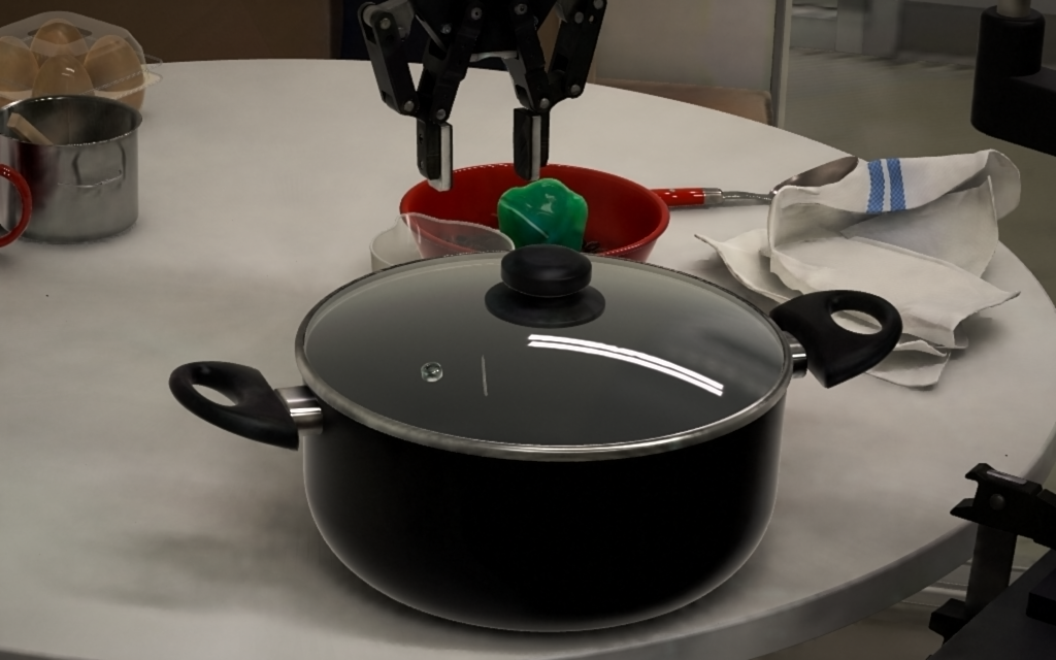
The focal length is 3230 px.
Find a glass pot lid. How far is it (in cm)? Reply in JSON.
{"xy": [594, 342], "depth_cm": 157.5}
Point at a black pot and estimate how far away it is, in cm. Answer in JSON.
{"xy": [592, 536], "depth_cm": 153.0}
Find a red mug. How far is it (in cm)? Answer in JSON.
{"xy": [7, 174], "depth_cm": 195.3}
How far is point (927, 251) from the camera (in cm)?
201.4
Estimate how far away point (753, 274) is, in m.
1.972
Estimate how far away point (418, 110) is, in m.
1.703
